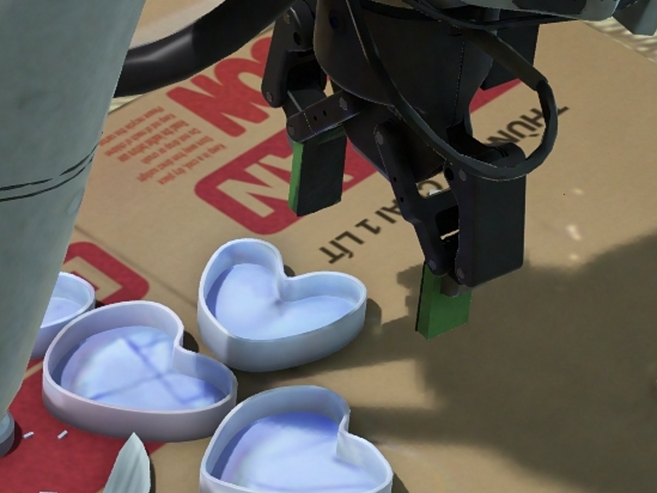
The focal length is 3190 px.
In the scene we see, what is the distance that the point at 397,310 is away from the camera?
152.5 centimetres

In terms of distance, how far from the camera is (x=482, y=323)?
1.522 m

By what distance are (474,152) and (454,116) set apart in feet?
0.064

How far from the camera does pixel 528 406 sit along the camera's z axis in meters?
1.479

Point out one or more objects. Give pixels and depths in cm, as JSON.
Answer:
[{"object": "white heart mould", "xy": [320, 320], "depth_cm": 150.7}]

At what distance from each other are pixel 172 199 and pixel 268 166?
56 millimetres

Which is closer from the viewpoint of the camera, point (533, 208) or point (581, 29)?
point (533, 208)

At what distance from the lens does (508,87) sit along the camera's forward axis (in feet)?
5.484

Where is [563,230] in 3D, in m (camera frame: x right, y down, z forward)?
(0.116, -0.008, 1.582)

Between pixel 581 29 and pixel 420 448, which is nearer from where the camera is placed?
pixel 420 448

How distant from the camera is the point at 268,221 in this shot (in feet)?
5.147

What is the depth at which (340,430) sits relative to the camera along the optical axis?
142.7 centimetres

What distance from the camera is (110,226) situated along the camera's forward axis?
61.25 inches

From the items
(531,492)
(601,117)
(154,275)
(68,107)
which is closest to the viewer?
(68,107)

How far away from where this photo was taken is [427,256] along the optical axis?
1334mm

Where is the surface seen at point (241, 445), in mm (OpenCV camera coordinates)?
(-39, 90, 1436)

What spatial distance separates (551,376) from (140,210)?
0.224m

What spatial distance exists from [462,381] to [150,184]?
201 millimetres
